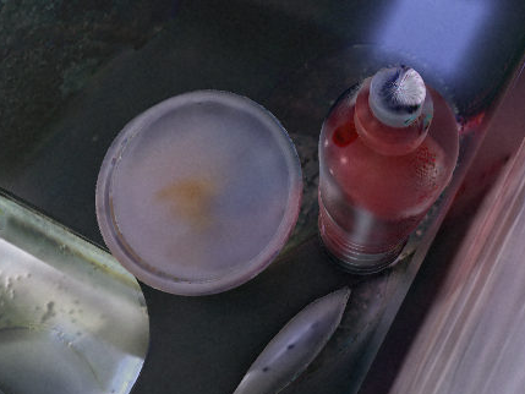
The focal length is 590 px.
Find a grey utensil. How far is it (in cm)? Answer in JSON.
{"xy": [312, 330], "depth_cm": 36.6}
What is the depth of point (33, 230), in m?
0.593
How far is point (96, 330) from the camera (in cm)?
57.3
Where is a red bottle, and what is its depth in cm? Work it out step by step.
Position in the image: (361, 206)
Edge pixels: (319, 174), (450, 177)
Size in pixels = sqrt((450 - 319)^2 + (177 - 174)^2) = 131 px
Physical size ≈ 5.1 cm
Distance from the camera = focal length * physical size / size in pixels = 590 * 5.1 / 131 = 23.0 cm
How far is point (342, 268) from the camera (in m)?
0.377
